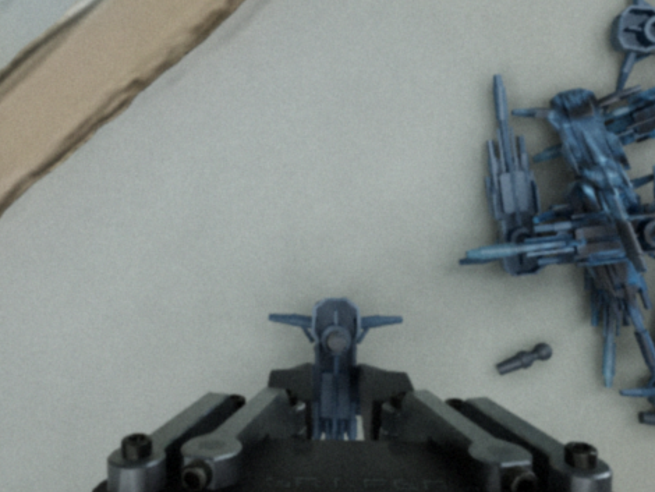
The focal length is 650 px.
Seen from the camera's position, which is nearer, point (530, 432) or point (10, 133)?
point (530, 432)

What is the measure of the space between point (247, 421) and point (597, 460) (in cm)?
6.4

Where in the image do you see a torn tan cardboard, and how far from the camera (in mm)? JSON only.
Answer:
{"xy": [50, 116], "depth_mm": 260}

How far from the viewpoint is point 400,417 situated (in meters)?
0.157

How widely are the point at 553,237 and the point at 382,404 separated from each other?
0.360ft

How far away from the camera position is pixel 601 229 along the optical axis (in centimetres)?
23.9

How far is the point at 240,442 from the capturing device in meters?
0.125

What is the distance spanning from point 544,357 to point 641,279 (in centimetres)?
4.7

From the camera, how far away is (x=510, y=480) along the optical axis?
113mm

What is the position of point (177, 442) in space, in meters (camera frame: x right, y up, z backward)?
(-0.028, -0.037, -0.123)

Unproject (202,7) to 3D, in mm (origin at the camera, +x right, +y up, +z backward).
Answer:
(-50, 95, -257)

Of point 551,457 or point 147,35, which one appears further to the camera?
point 147,35

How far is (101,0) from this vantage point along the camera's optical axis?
0.840 feet

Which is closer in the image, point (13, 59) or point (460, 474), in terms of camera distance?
point (460, 474)

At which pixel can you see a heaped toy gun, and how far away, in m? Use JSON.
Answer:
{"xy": [576, 110], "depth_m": 0.247}

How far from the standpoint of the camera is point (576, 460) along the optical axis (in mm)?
114

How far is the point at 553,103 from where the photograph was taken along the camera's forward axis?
25.4 centimetres

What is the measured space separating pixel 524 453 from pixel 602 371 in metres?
0.168

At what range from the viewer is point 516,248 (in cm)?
24.1
